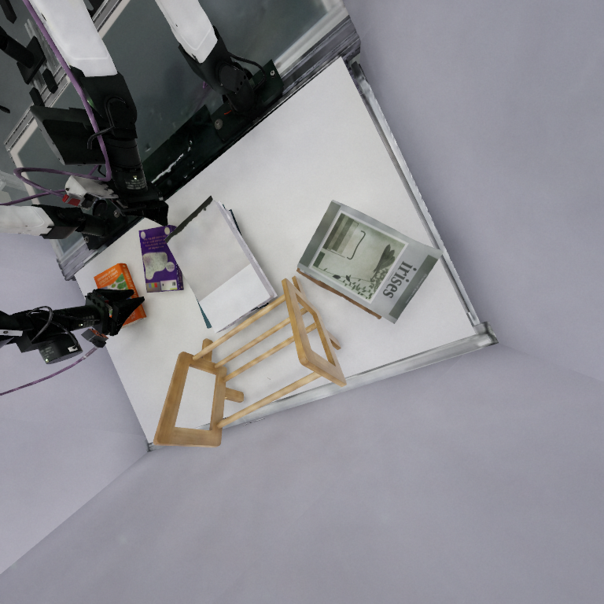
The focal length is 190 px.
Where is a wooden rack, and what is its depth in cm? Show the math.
Pixel: (179, 434)
Opposite edges: (163, 404), (325, 327)
Size in the image = sqrt((325 - 163)^2 + (404 - 327)^2) = 179 px
Actual size: about 38.2 cm
Depth = focal length * actual size / size in the image = 190 * 38.2 / 179 = 40.5 cm
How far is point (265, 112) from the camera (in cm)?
48.9
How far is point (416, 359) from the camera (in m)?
0.469
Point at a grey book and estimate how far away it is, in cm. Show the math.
Pixel: (336, 255)
Opposite edges: (315, 232), (419, 287)
Size in the image = sqrt((419 - 315)^2 + (287 - 232)^2) = 118 px
Actual size: about 21.8 cm
Depth = focal length * actual size / size in the image = 190 * 21.8 / 118 = 35.1 cm
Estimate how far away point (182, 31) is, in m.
0.317
